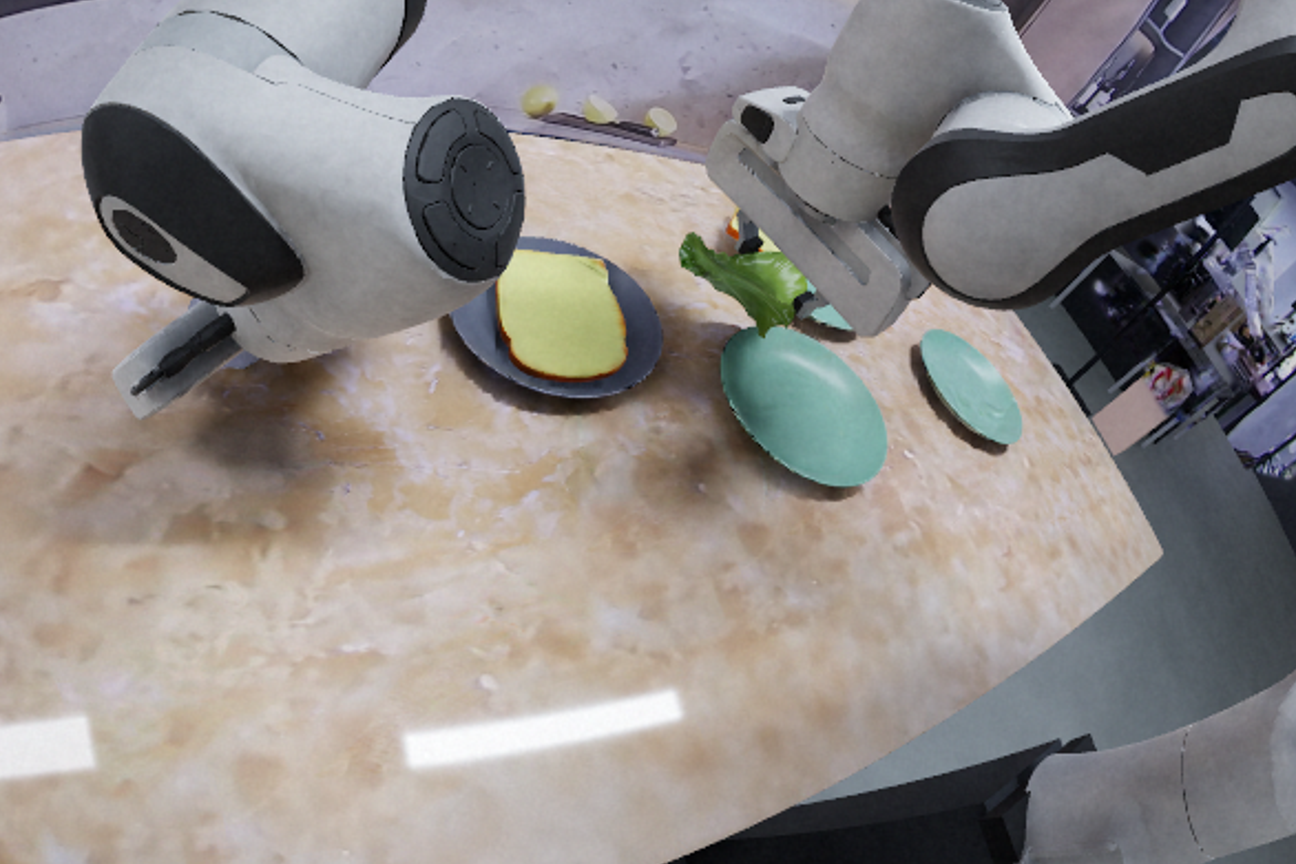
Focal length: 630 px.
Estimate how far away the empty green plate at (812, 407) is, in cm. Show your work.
True size ≈ 17.8 cm
Opposite edges: (734, 335), (875, 477)
Apparent size = √((875 − 734)² + (477 − 335)²) = 200 px
Distance = focal length × true size / apparent size = 630 × 17.8 / 200 = 56.1 cm
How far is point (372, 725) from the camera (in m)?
0.283
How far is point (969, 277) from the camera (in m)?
0.278
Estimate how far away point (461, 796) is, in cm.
28.2
